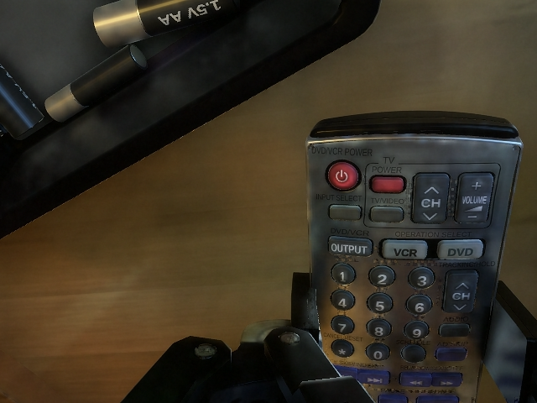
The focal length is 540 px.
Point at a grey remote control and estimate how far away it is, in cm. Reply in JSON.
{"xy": [425, 250], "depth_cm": 13.8}
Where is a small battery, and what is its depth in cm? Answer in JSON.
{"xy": [116, 71], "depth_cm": 19.2}
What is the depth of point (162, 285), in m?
0.262
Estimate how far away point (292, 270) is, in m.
0.250
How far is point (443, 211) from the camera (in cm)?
13.2
